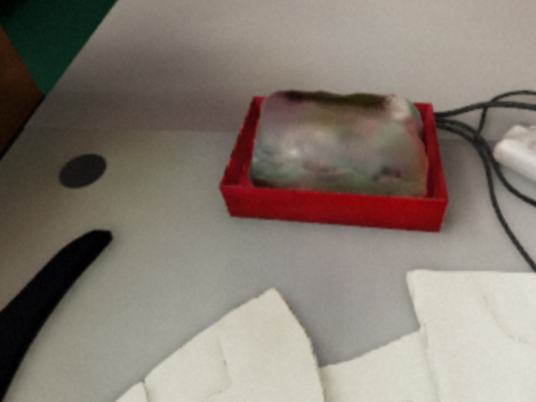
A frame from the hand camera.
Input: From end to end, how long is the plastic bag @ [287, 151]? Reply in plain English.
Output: Estimated 16.6 cm.
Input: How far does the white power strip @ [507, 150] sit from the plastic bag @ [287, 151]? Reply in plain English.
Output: Approximately 23.9 cm.
